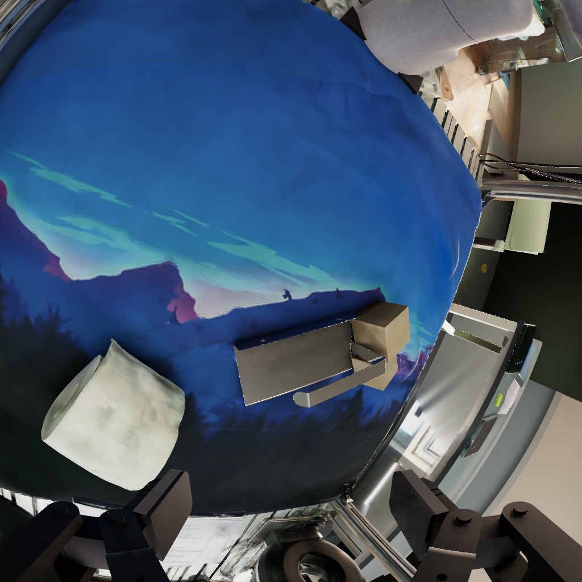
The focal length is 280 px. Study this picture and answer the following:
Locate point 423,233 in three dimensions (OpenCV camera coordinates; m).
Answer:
(0.225, -0.097, 0.441)

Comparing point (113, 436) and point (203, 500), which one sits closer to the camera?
point (113, 436)

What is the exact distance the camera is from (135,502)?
69 millimetres

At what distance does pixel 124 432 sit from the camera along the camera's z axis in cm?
20.6

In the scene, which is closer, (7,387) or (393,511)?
(393,511)

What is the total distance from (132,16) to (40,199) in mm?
230

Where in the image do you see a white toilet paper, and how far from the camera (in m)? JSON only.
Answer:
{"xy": [125, 447], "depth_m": 0.203}

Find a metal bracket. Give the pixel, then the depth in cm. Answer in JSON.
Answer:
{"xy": [315, 353], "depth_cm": 38.1}

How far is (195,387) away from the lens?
31.5 centimetres

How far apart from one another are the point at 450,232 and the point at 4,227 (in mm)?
673

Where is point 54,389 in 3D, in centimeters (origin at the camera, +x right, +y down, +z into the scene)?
(-27.1, 11.3, 23.2)

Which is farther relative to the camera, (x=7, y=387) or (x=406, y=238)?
(x=406, y=238)

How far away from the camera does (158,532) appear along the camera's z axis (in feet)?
0.200

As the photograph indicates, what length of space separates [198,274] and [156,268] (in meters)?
0.046

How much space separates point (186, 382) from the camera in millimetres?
309

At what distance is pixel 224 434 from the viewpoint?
0.348 meters

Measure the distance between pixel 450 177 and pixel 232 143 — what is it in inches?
16.05

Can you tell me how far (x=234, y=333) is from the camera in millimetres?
324

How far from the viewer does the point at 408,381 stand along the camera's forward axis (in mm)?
519
